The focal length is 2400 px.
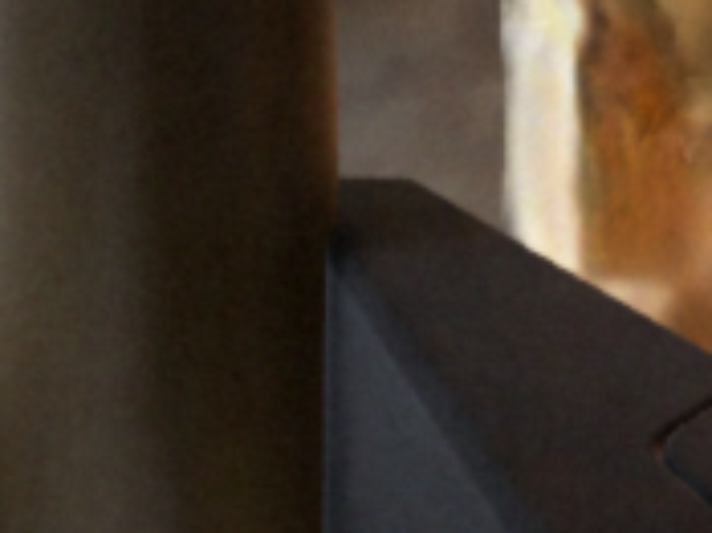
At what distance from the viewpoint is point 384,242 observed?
0.307 feet

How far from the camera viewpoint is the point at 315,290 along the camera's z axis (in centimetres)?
9.6

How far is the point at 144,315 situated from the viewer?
90 mm

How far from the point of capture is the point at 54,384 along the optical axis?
90 millimetres

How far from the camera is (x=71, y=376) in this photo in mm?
90

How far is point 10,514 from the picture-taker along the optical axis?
0.304 ft

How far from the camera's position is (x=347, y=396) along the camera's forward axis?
0.295 feet

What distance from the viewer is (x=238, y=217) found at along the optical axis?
0.091 metres

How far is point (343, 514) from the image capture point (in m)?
0.093
